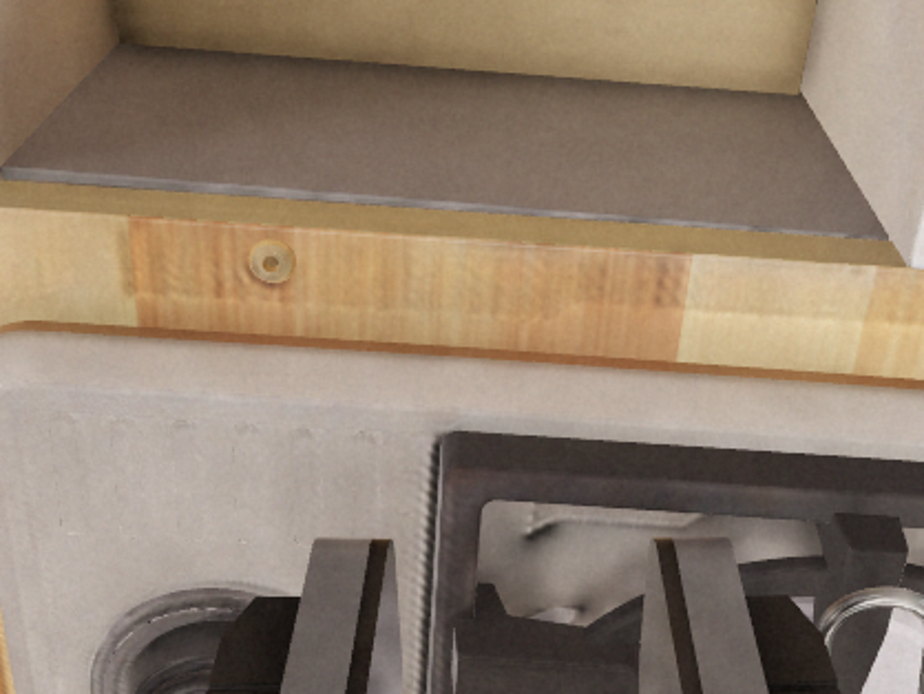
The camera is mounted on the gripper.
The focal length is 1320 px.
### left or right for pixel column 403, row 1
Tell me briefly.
The answer is left.

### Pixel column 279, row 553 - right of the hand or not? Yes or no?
no

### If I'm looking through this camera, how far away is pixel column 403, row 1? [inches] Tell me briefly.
Looks like 10.7 inches.

